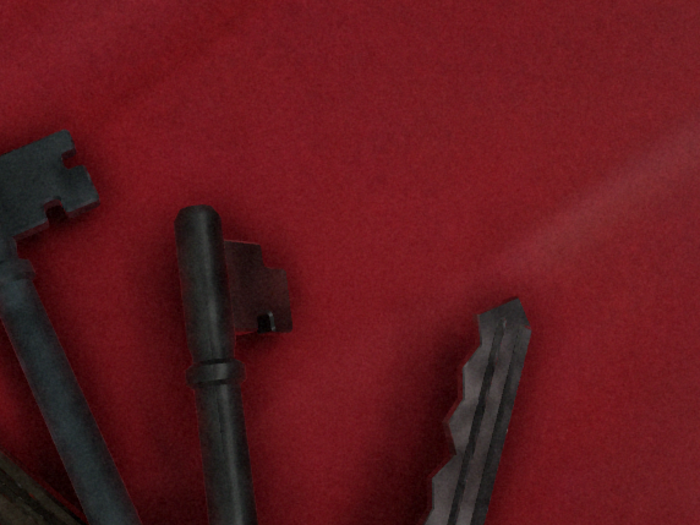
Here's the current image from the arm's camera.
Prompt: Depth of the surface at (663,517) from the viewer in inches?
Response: Roughly 4.7 inches.

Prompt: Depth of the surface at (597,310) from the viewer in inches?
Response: Roughly 4.8 inches.

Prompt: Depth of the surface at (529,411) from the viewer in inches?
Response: Roughly 4.8 inches.

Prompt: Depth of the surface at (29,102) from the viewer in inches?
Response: Roughly 4.9 inches.

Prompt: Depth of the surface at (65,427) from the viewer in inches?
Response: Roughly 4.3 inches.

